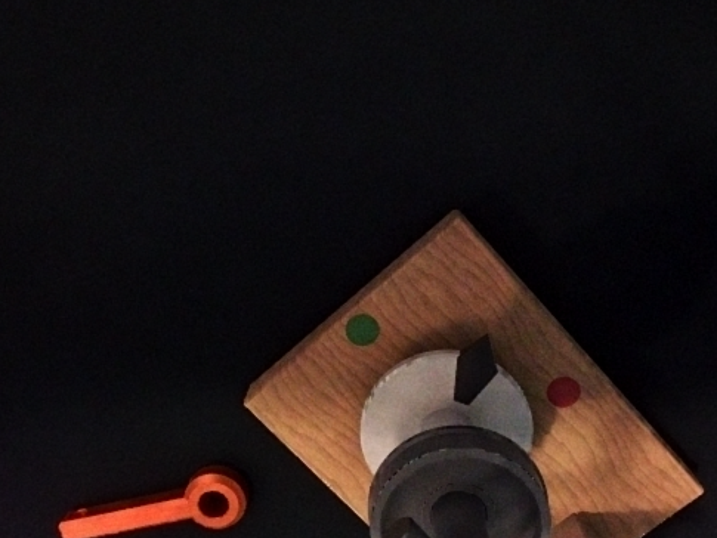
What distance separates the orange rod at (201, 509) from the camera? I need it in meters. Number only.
0.328
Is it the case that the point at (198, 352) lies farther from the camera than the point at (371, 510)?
yes
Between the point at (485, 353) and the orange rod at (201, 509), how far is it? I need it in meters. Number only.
0.140
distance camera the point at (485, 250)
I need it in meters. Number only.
0.285
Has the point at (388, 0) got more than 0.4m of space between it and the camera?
no
